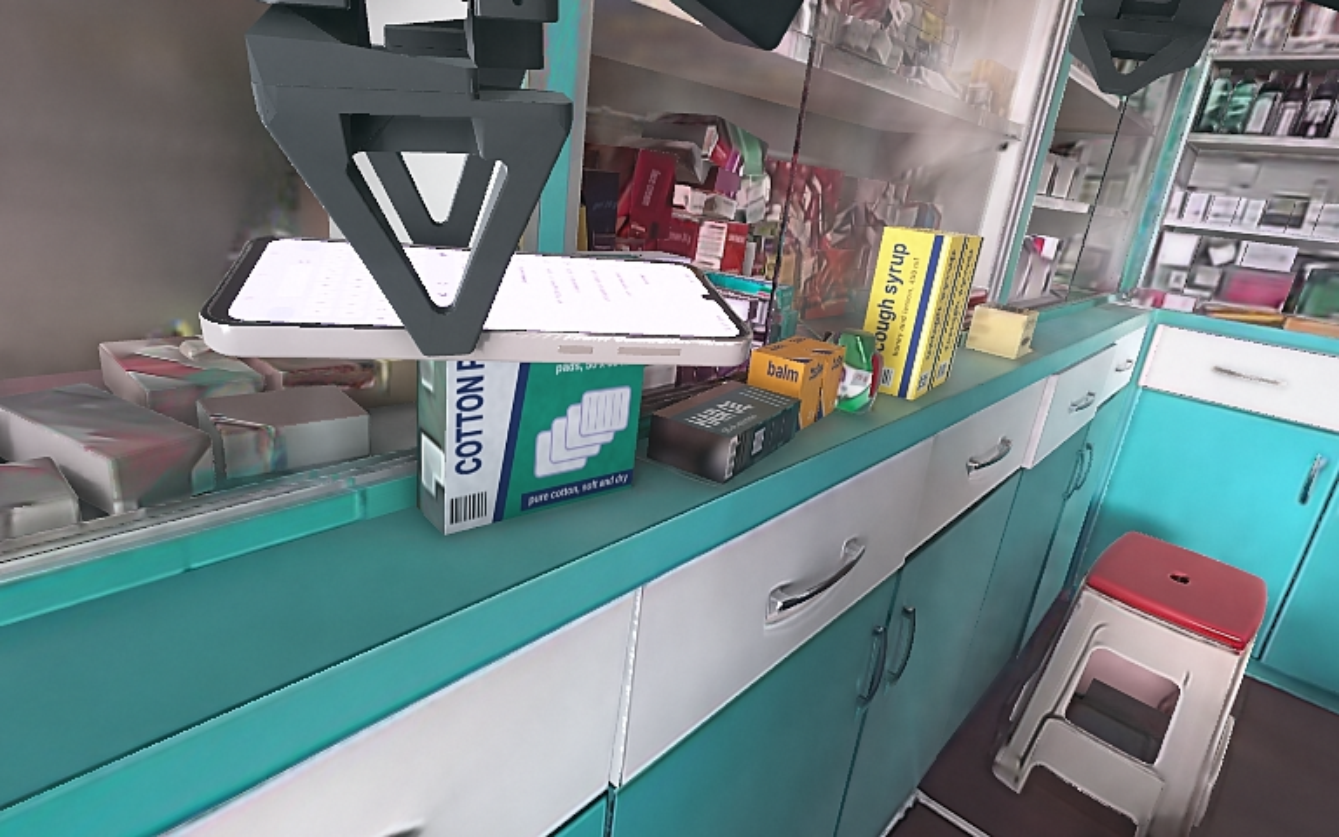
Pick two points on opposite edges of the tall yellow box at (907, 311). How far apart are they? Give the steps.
Real size ≈ 17.2 cm
Endpoints: (890, 393), (926, 230)
Apparent size = √((926 - 890)² + (393 - 230)²) = 167 px
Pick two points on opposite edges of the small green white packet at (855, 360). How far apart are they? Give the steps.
Real size ≈ 8.3 cm
Endpoints: (850, 327), (863, 413)
Apparent size = √((863 - 850)² + (413 - 327)²) = 87 px
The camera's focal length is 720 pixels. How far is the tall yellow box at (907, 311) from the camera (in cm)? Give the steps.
Depth = focal length × real size / apparent size = 720 × 17.2 / 167 = 74.2 cm
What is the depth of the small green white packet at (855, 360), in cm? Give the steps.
Depth = focal length × real size / apparent size = 720 × 8.3 / 87 = 68.7 cm
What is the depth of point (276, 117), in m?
0.15
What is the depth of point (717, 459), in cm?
49.8
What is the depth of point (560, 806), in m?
0.47
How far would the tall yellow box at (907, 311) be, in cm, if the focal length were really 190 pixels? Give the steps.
Depth = focal length × real size / apparent size = 190 × 17.2 / 167 = 19.6 cm
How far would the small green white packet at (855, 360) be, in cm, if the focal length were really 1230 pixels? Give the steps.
Depth = focal length × real size / apparent size = 1230 × 8.3 / 87 = 117.3 cm
